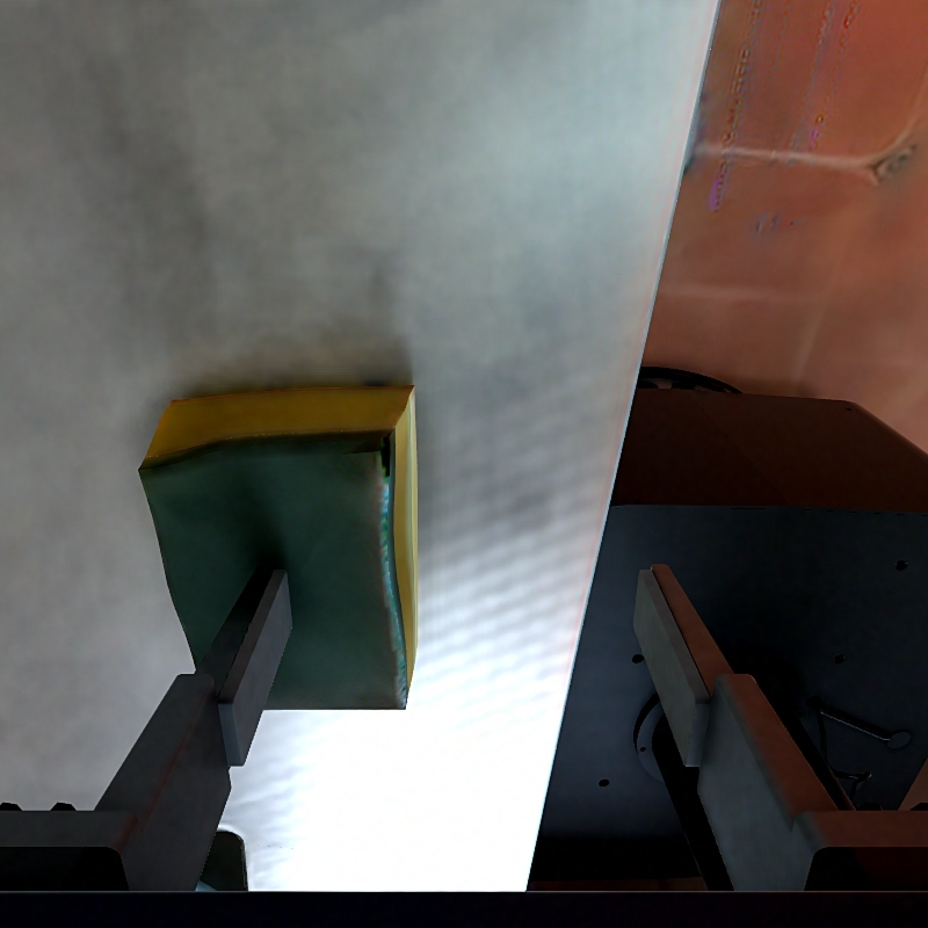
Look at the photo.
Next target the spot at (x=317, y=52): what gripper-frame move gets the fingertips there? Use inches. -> It needs 1 inch to the left, 5 inches up and 1 inch forward.
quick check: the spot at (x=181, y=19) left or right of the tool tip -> Left, no doubt.
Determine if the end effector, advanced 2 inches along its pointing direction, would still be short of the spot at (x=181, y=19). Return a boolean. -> false
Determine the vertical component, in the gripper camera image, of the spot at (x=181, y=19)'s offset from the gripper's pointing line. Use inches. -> A correction of 5 inches up.
